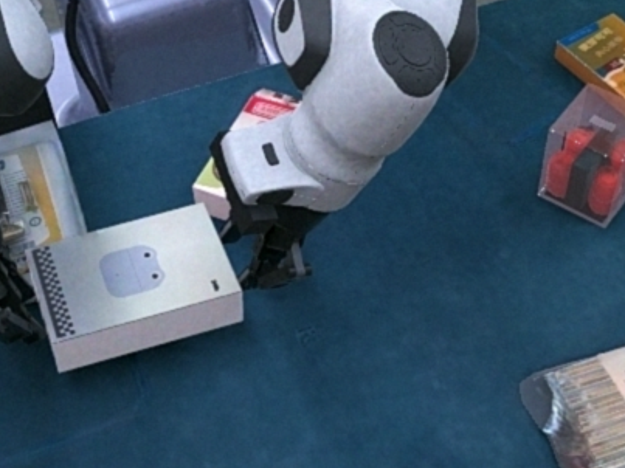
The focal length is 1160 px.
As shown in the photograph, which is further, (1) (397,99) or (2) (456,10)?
(2) (456,10)

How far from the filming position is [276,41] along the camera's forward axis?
97.3 centimetres

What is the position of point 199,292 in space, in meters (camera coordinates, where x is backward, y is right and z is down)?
(-1.090, -0.106, 0.055)

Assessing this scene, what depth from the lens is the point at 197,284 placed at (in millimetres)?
1096

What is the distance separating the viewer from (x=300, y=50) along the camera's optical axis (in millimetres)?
939

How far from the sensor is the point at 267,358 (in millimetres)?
1157

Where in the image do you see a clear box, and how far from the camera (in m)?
[596, 183], 1.201 m

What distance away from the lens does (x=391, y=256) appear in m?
1.229

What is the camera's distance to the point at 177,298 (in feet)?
3.557

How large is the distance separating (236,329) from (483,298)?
0.253 m

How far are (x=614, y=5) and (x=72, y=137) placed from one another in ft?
2.263

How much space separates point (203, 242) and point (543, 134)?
436 mm

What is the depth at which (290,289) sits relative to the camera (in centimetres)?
120.8

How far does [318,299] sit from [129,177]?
276 mm

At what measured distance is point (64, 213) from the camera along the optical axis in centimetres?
127.2

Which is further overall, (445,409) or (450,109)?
(450,109)

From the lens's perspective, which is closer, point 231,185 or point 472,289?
point 231,185

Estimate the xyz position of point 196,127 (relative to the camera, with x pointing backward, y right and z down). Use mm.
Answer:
(-1355, -136, -125)
